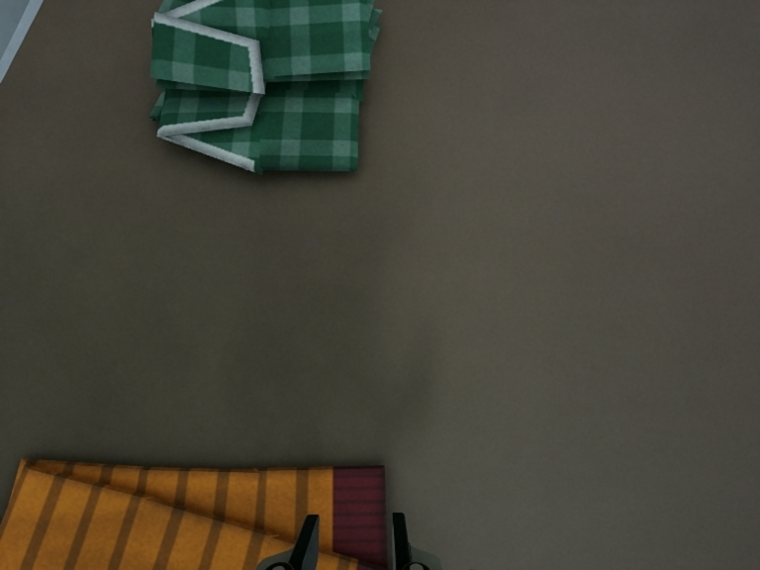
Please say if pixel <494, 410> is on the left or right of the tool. right
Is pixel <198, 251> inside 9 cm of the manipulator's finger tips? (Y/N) N
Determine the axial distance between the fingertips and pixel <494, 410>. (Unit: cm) 4.2 cm
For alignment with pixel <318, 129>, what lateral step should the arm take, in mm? 37 mm left
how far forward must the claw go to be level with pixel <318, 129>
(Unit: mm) 62 mm
